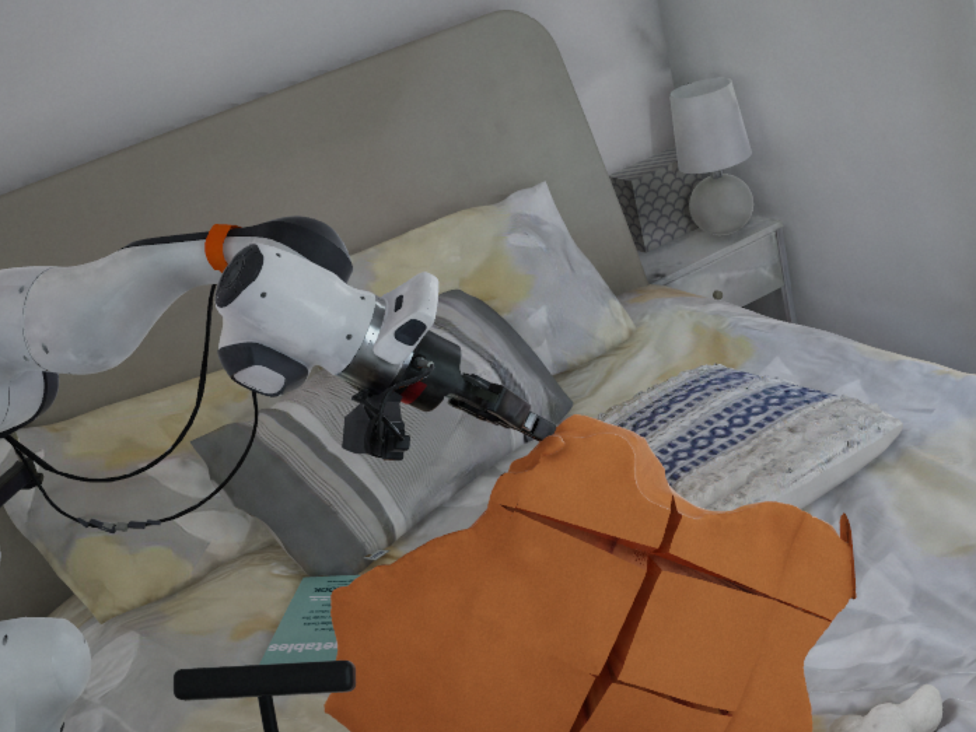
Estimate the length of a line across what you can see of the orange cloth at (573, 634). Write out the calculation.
Real size ≈ 49.4 cm
Edges: (349, 585), (806, 686)
Apparent size = √((806 − 349)² + (686 − 585)²) = 468 px
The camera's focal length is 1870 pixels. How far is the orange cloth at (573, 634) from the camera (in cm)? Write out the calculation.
Distance from the camera = focal length × real size ÷ apparent size = 1870 × 49.4 ÷ 468 = 197.4 cm
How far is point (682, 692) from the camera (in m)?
1.939
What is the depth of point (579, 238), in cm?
383.6
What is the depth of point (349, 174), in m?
3.549
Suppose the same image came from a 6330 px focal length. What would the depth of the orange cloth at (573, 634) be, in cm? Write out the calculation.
Distance from the camera = focal length × real size ÷ apparent size = 6330 × 49.4 ÷ 468 = 668.2 cm
